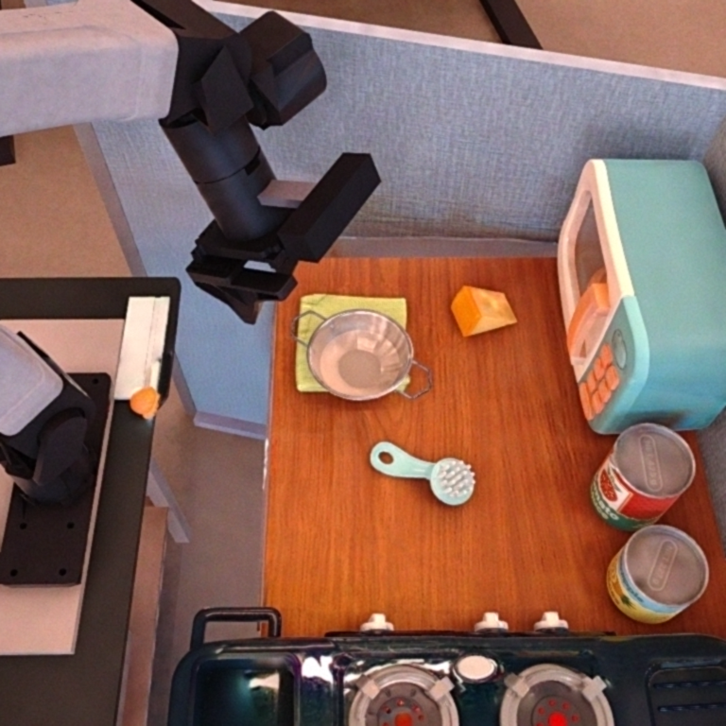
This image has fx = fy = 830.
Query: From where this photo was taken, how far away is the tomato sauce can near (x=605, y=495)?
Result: 70cm.
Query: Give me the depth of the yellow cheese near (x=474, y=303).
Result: 80cm.
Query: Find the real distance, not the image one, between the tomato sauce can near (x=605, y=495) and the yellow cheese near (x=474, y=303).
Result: 22cm.
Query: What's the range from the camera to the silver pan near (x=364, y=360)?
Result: 80cm.
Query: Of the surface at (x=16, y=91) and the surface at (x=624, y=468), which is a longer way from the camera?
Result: The surface at (x=624, y=468).
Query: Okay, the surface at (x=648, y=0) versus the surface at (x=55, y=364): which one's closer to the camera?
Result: The surface at (x=55, y=364).
